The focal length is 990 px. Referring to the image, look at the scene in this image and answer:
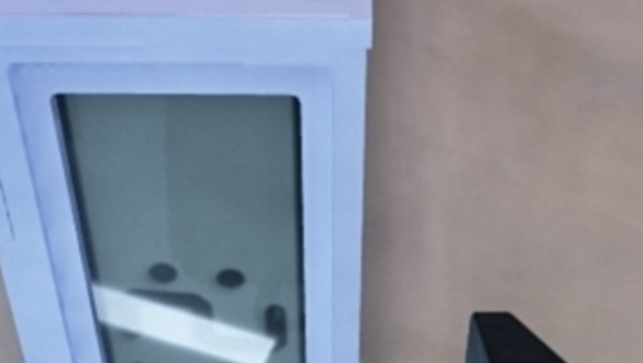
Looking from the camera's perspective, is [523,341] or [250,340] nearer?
[523,341]

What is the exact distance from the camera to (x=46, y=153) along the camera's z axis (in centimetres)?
8.7

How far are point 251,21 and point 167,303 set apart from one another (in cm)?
3.4

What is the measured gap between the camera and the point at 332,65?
0.080 meters

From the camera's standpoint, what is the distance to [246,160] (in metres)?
0.088

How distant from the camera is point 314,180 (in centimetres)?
8.8

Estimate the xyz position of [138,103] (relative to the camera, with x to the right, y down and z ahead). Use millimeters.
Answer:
(-16, -7, 85)

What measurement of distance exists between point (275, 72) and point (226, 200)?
0.050ft

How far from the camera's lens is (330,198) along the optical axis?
89 millimetres

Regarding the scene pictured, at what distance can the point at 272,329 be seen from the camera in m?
0.100

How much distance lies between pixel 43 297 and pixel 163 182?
0.017m

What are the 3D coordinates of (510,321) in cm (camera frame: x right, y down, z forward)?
(1.6, 1.2, 8.5)

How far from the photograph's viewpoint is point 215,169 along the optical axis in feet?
0.292

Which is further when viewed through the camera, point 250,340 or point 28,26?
point 250,340

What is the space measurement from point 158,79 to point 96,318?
0.029m

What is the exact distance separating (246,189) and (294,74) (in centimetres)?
1.4

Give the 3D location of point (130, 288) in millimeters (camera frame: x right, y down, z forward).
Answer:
(-19, 11, 97)

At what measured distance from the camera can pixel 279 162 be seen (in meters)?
0.088

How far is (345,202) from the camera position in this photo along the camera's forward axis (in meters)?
0.087
